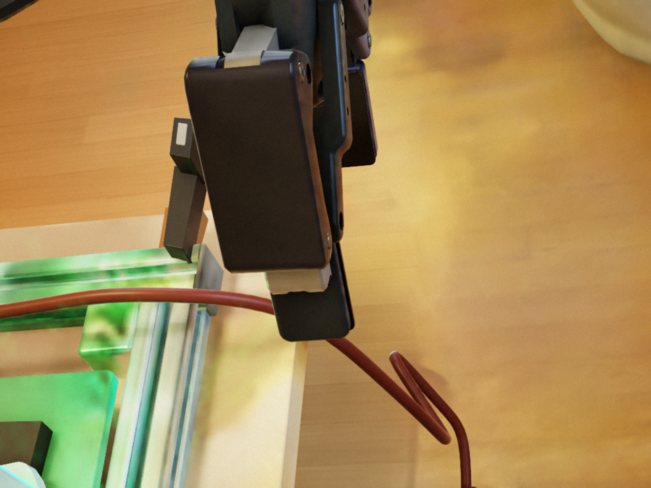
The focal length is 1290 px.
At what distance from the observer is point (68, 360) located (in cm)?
90.1

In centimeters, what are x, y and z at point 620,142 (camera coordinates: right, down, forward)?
(40.0, -13.8, 175.5)

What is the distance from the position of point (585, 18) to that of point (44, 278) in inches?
46.76

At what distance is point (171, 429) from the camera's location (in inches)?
31.71

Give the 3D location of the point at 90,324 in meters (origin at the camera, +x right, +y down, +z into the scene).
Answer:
(-0.158, 0.054, 0.871)

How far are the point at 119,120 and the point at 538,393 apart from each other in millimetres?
851

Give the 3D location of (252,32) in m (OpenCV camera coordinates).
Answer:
(-0.019, -0.054, 0.331)

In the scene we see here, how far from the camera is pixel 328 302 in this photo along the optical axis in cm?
37.4

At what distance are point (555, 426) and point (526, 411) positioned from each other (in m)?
0.041

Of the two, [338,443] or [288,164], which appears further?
[338,443]

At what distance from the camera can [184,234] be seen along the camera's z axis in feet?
2.851

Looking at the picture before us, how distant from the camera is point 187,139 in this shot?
89.2 centimetres

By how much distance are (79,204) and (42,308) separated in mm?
1177

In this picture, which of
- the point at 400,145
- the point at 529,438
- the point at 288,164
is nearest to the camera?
the point at 288,164

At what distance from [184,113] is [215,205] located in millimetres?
1726

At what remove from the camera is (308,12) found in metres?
0.347

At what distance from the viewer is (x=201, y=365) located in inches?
33.95

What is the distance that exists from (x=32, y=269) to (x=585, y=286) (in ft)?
2.992

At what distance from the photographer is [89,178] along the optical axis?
6.608ft

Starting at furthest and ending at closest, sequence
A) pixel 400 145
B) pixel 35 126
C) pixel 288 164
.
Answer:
pixel 35 126
pixel 400 145
pixel 288 164

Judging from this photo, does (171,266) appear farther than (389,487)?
No

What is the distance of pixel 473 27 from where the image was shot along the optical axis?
1950 mm
